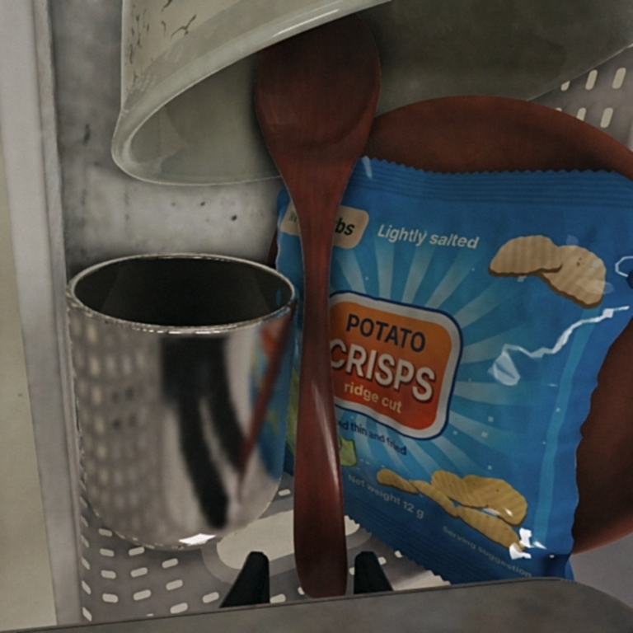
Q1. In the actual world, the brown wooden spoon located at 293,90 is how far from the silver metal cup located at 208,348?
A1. 93 mm

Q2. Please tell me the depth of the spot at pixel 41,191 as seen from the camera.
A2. 72 mm

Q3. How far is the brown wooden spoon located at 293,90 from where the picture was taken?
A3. 159 mm

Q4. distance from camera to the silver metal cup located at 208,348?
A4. 119 mm

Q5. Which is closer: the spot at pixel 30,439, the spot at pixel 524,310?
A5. The spot at pixel 524,310

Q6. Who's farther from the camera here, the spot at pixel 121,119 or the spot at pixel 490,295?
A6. The spot at pixel 490,295

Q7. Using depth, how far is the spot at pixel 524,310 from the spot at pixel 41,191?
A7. 104 mm

